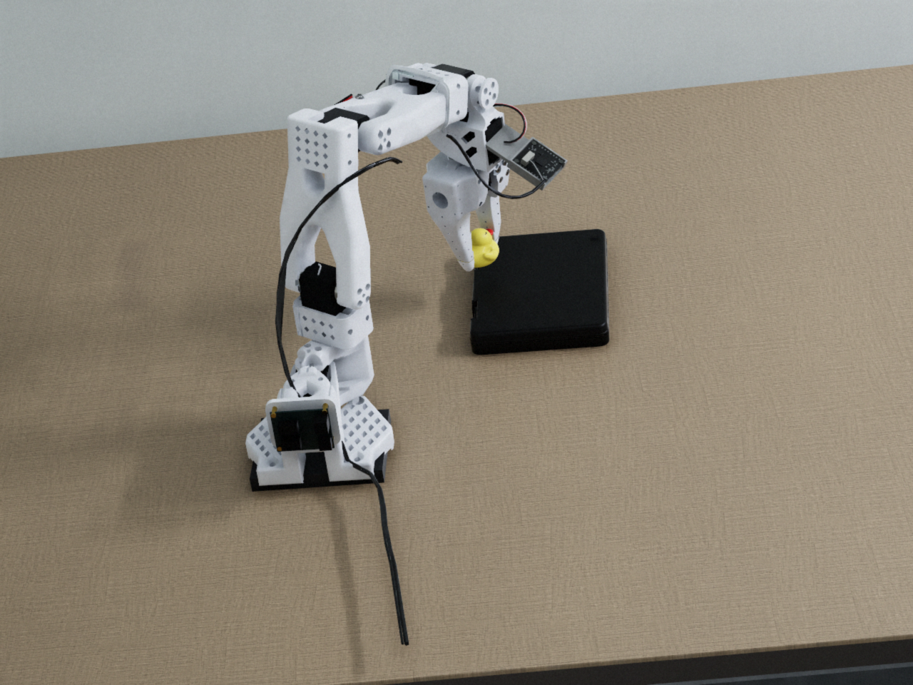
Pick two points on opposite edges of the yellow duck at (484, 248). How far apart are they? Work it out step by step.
Real span: about 3.0 cm
Edges: (484, 229), (485, 266)
Apparent span = sqrt((485 - 484)^2 + (266 - 229)^2) = 37 px
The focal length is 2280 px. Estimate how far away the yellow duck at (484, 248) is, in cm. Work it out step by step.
Distance from the camera = focal length * real span / apparent span = 2280 * 3.0 / 37 = 184.9 cm
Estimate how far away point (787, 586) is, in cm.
154.1
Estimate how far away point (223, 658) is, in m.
1.546
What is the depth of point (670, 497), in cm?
163.8
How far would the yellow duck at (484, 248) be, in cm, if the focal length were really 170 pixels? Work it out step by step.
Distance from the camera = focal length * real span / apparent span = 170 * 3.0 / 37 = 13.8 cm
